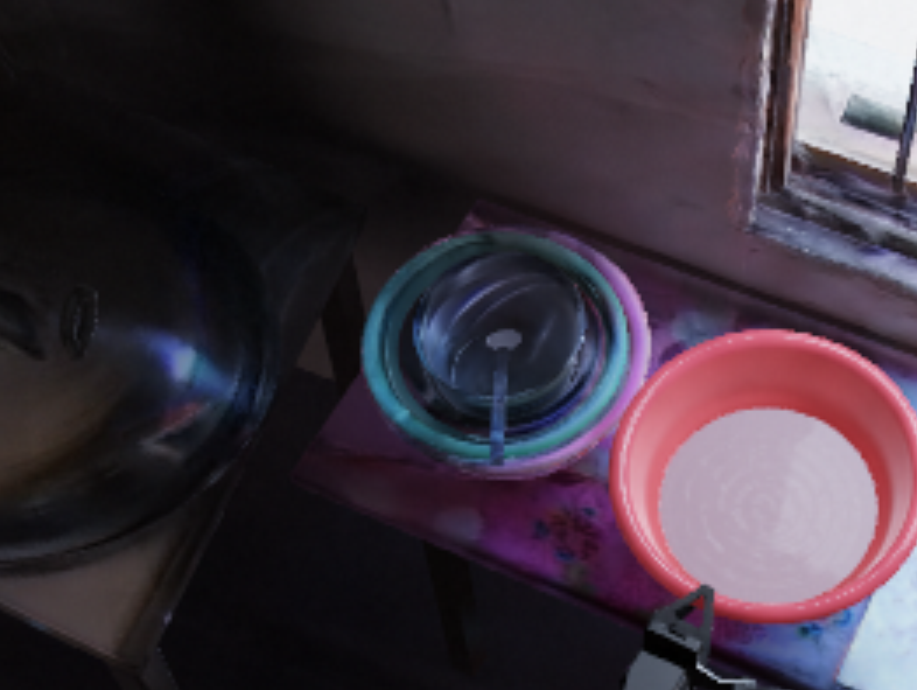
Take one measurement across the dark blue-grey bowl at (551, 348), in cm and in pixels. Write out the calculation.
Real size ≈ 20.7 cm
Edge pixels: (413, 336), (583, 336)
Apparent size = 583 - 413 = 170 px
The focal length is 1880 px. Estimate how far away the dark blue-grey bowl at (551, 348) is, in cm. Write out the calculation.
Distance = focal length × real size / apparent size = 1880 × 20.7 / 170 = 228.9 cm
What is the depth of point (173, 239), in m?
2.483
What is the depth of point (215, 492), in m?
2.365
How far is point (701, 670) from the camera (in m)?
2.030
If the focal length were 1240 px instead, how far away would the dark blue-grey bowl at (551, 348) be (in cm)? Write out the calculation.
Distance = focal length × real size / apparent size = 1240 × 20.7 / 170 = 151.0 cm
